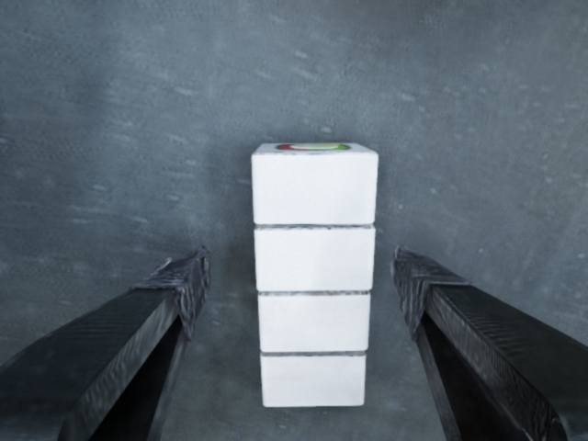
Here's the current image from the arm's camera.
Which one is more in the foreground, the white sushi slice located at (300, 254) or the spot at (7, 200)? the white sushi slice located at (300, 254)
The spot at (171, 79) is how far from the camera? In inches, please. 5.4 in
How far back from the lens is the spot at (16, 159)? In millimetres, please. 146 mm
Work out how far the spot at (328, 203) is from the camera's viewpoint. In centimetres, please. 11.1 cm
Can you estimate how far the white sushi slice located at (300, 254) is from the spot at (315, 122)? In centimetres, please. 5.4 cm
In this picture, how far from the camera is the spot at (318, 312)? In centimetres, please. 12.2 cm
